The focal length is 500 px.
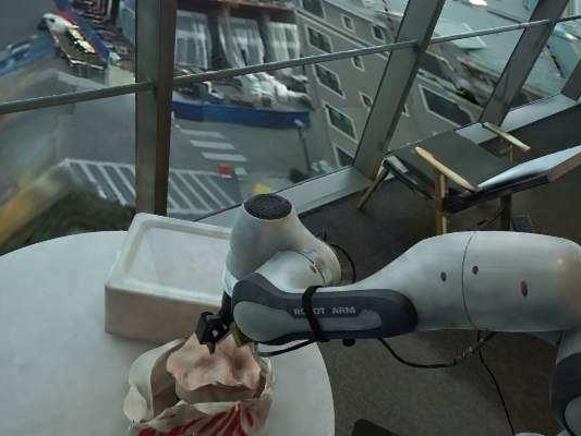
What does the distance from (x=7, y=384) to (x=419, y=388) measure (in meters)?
1.617

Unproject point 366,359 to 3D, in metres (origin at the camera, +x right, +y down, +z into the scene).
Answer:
(0.335, 0.621, 2.185)

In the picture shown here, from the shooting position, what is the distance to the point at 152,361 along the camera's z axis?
104.6 centimetres

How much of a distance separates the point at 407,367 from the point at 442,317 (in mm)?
1775

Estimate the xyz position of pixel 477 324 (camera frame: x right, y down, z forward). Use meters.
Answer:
(0.199, 0.113, 0.530)

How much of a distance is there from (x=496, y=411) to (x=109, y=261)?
1.718 metres

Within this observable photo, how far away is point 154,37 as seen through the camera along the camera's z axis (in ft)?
5.415

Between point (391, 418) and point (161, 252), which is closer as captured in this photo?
point (161, 252)

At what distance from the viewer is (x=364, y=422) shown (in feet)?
3.808

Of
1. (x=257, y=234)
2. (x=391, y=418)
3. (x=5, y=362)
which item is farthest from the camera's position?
(x=391, y=418)

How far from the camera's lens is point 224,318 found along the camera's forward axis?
0.845m

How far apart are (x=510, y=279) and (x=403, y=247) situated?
2.346 m

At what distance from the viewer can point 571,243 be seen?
49.4 centimetres

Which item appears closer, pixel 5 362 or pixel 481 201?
pixel 5 362

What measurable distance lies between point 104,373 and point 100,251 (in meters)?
0.385

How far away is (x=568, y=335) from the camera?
49.9 centimetres

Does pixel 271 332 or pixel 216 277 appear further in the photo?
pixel 216 277

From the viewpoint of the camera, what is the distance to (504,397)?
217.9 cm

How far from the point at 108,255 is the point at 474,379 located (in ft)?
5.534

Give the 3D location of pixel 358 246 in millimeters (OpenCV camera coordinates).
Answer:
(370, 159, 2726)

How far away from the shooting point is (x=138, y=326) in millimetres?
1172

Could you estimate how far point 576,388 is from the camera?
43.8 cm

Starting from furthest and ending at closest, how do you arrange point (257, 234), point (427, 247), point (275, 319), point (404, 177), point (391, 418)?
point (404, 177) > point (391, 418) > point (257, 234) > point (275, 319) > point (427, 247)
